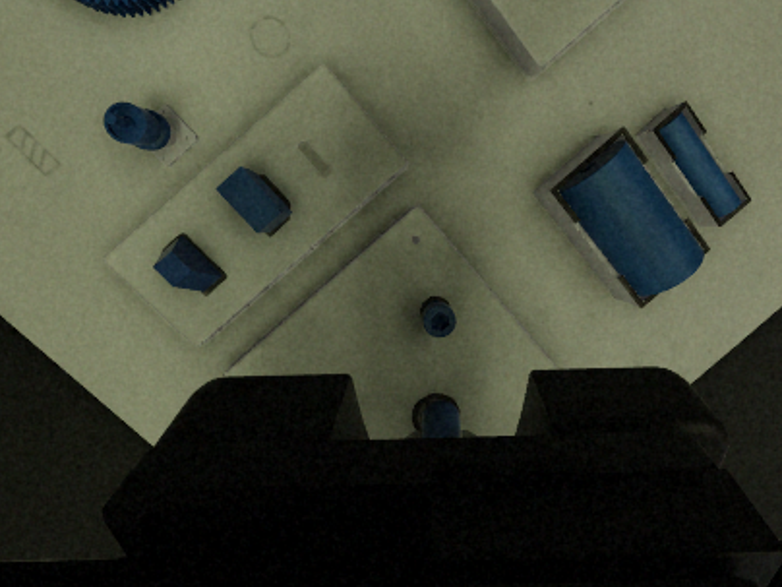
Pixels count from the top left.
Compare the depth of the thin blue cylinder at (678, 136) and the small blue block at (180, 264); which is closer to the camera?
the small blue block
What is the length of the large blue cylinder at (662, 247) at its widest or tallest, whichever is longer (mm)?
~60mm
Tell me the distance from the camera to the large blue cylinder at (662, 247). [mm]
~156mm
